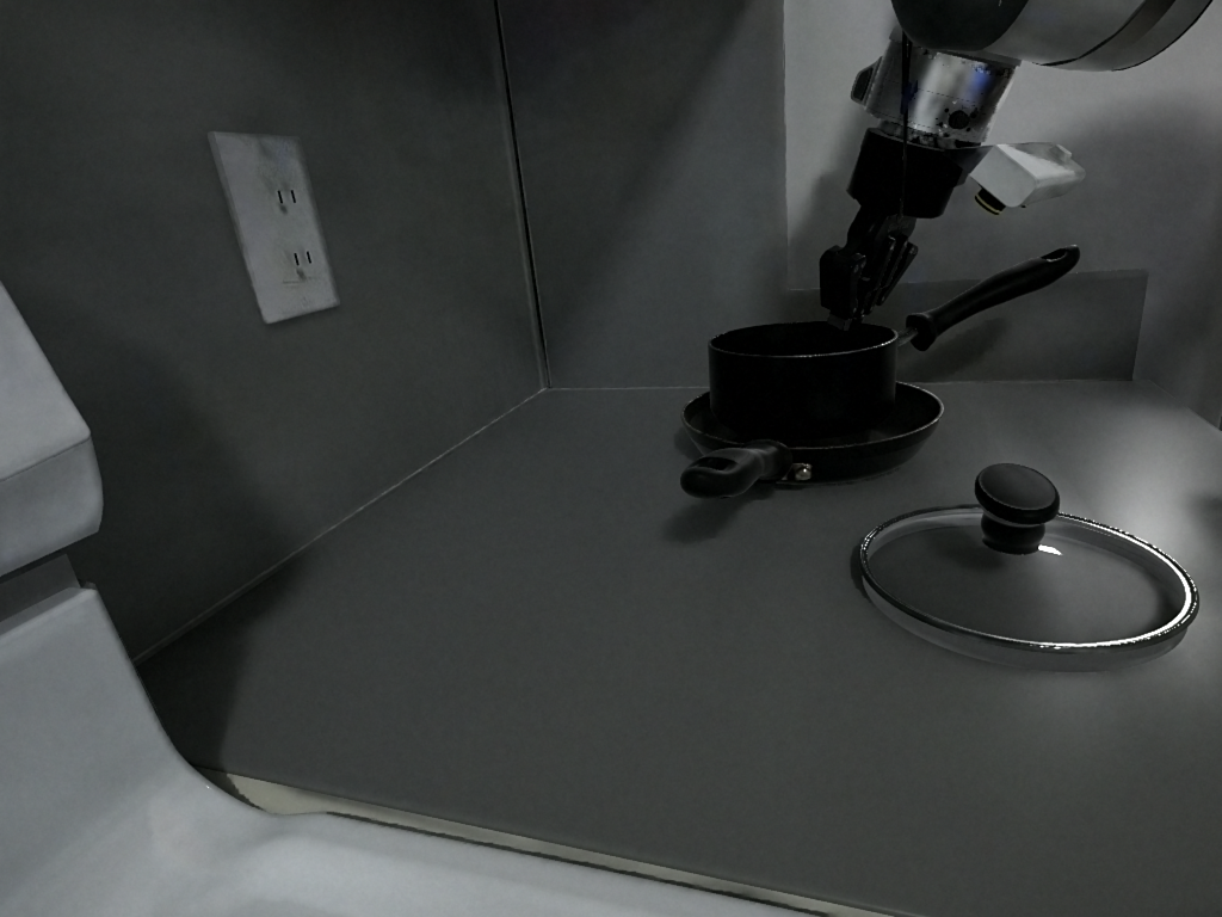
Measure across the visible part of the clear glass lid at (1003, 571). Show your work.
Physical span ≈ 14.5 cm
Edges: (910, 511), (1146, 662)
Apparent span = √((1146 − 910)² + (662 − 511)²) = 280 px
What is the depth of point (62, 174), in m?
0.334
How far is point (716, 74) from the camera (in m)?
0.684
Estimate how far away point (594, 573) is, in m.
0.416
